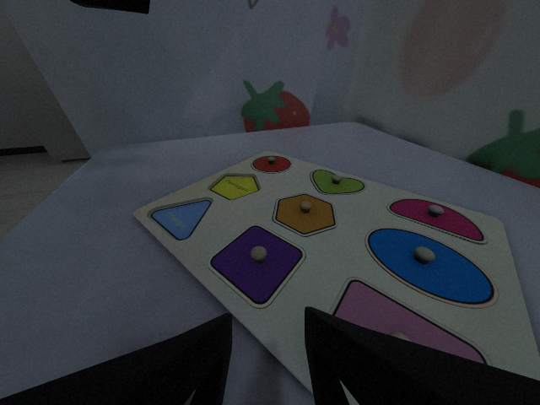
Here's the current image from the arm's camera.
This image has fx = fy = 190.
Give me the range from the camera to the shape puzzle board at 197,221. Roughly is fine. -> 20 cm.
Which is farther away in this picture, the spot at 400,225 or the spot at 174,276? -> The spot at 400,225.
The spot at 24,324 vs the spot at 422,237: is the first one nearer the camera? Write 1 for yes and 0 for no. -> 1
